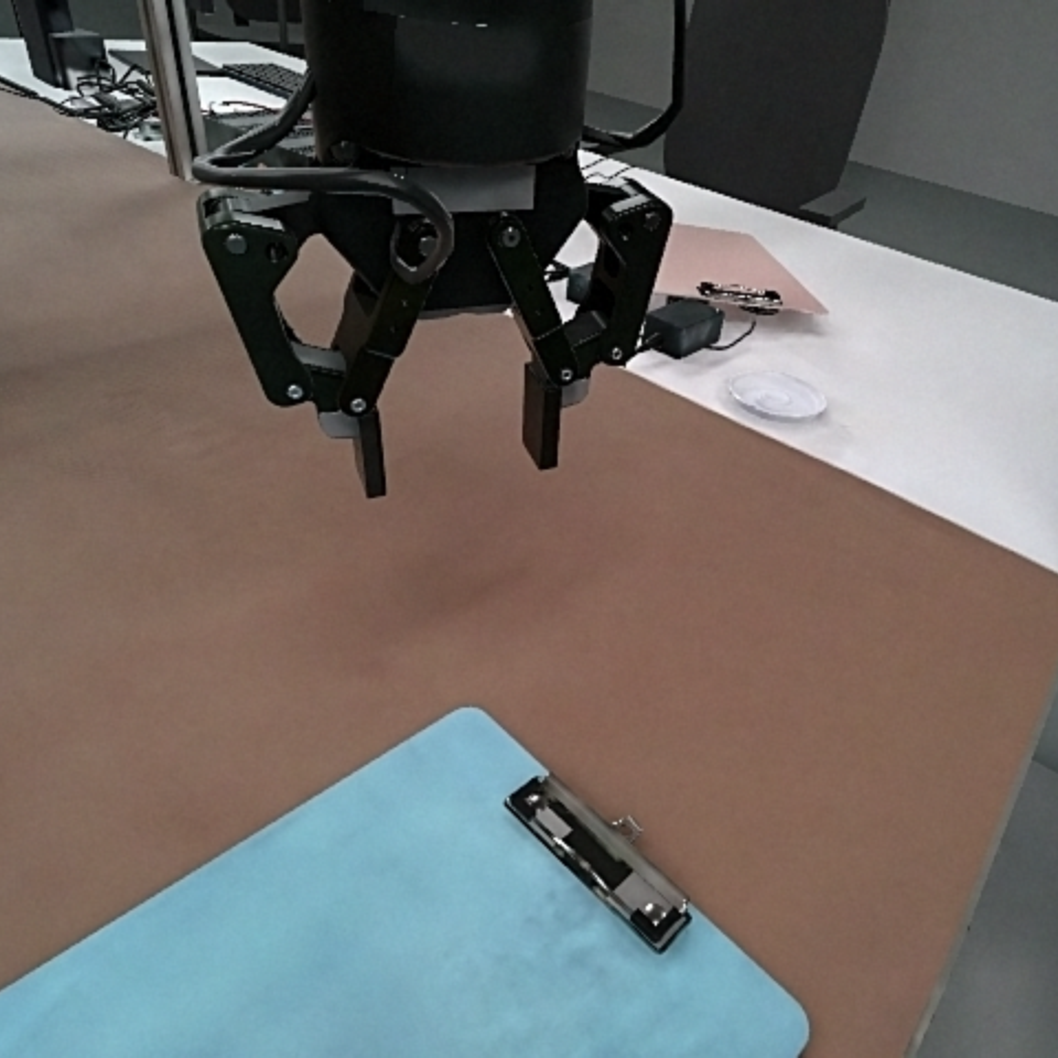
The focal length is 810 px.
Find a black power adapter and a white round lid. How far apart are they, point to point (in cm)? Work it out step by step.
Black power adapter: at (679, 331), depth ~ 84.0 cm
White round lid: at (759, 395), depth ~ 80.9 cm
Difference in the image plane ~ 10.5 cm
Depth difference = 84.0 - 80.9 = 3.1 cm
Total distance = sqrt(difference in the image plane**2 + depth difference**2) = sqrt(10.5**2 + 3.1**2) = 10.9 cm
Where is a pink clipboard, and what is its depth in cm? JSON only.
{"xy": [750, 281], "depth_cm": 100.5}
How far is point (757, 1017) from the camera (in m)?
0.329
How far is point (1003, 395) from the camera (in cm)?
90.4
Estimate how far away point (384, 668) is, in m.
0.456
